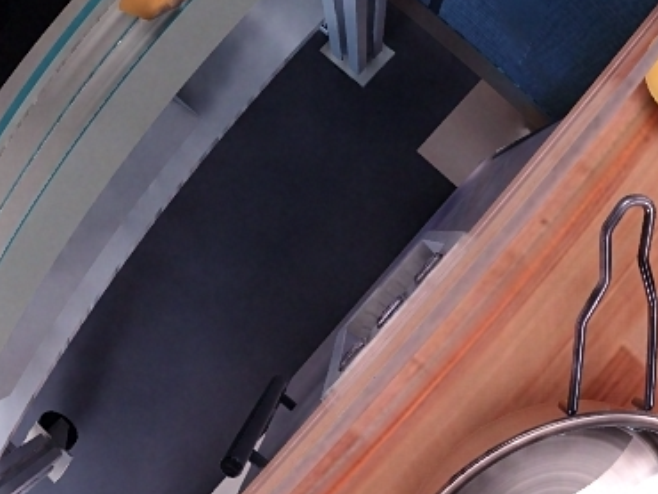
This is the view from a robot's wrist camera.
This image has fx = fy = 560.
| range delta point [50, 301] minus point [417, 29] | -19.8 cm |
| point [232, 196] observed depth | 67.1 cm |
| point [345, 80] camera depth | 65.7 cm |
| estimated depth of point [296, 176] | 66.5 cm |
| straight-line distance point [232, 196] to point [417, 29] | 30.7 cm |
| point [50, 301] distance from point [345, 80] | 41.8 cm |
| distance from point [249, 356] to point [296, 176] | 22.6 cm |
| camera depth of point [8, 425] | 50.5 cm |
